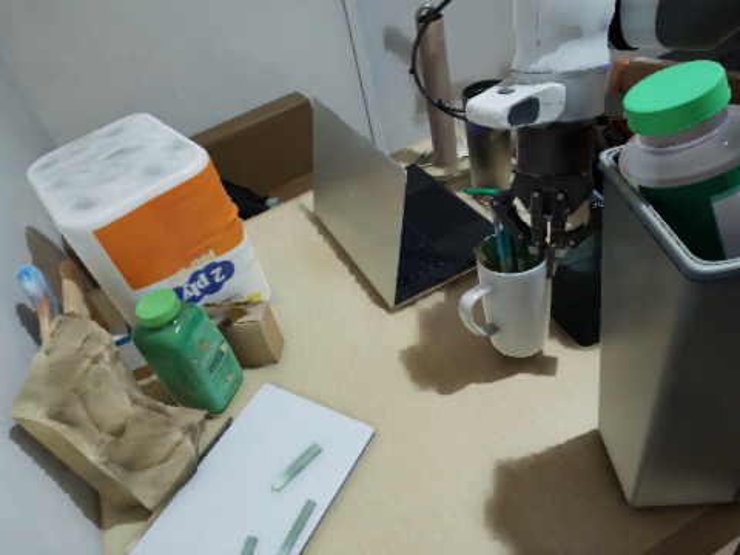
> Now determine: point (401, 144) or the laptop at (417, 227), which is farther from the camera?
point (401, 144)
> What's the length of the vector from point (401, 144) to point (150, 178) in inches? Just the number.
64.5
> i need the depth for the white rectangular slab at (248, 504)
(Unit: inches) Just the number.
26.0
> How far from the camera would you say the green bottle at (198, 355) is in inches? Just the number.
27.9
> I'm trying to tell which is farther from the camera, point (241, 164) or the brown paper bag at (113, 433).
point (241, 164)
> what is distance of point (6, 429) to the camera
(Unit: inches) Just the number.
22.4
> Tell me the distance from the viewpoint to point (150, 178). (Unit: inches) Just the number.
28.9
